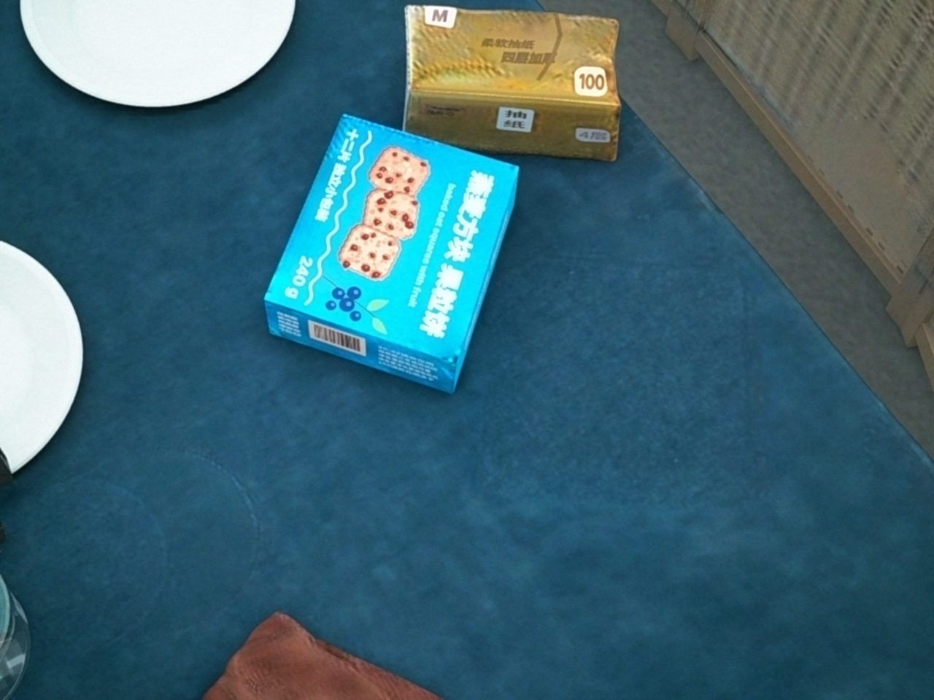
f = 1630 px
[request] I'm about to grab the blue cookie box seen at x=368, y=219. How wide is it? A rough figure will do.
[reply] 14 centimetres.
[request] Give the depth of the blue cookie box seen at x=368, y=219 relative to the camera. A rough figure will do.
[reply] 112 centimetres.
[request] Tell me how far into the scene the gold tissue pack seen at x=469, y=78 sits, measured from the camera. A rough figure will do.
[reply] 116 centimetres.
